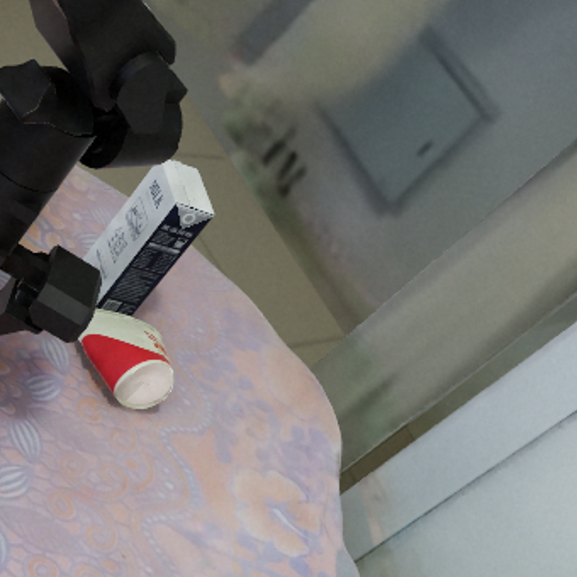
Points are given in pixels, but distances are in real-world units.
* **distance the point at (24, 65) to the point at (38, 457):** 29.9 centimetres
* **the point at (38, 457) depth estimate:** 79.1 centimetres
* **estimated depth of the point at (170, 569):** 80.2 centimetres
* **the point at (291, 506) distance to camera:** 94.9 centimetres
* **farther one between the point at (104, 370) and the point at (24, 65):** the point at (104, 370)
* **the point at (285, 379) depth:** 107.7 centimetres
* **estimated depth of the point at (206, 372):** 100.0 centimetres
